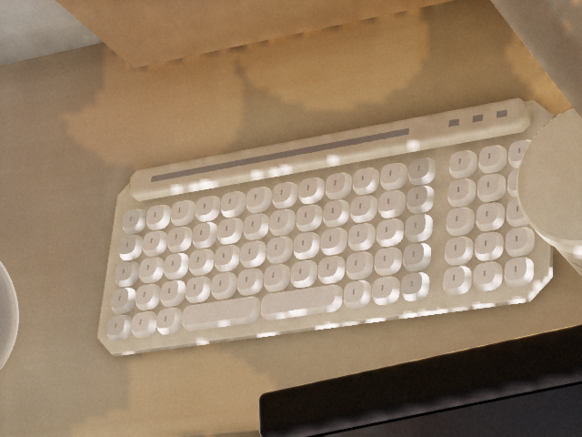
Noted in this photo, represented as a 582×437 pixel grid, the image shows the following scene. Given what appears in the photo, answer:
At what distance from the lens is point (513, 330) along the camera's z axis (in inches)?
34.79

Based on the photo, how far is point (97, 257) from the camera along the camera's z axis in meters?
1.04

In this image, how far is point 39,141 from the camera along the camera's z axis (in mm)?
1112

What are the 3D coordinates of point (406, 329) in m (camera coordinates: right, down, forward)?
(0.061, 0.058, 0.916)

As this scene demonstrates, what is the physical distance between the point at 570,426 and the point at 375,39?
2.234 ft

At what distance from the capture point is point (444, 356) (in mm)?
342

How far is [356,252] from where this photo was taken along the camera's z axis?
0.95 metres

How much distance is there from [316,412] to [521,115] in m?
0.59

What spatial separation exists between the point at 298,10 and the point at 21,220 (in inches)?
8.91

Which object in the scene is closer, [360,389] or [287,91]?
[360,389]

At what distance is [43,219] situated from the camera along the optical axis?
1081 mm

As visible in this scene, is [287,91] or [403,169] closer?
[403,169]

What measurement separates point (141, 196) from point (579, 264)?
12.74 inches

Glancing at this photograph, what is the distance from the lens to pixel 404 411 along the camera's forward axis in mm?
343

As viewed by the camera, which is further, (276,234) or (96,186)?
(96,186)

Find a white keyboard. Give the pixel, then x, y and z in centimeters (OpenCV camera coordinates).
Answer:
[335, 229], at (2.4, 0.6, 95.4)

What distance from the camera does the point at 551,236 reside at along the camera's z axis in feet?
2.55

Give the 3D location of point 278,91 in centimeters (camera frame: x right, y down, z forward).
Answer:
(-0.7, -7.5, 103.0)
